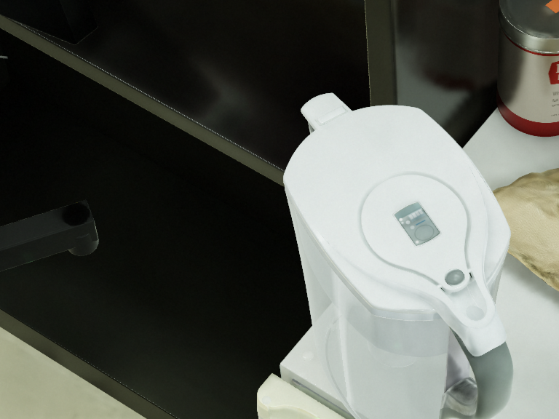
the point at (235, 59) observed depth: 7.4 ft
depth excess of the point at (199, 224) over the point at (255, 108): 2.3 ft
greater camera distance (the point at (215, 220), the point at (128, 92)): the point at (215, 220)
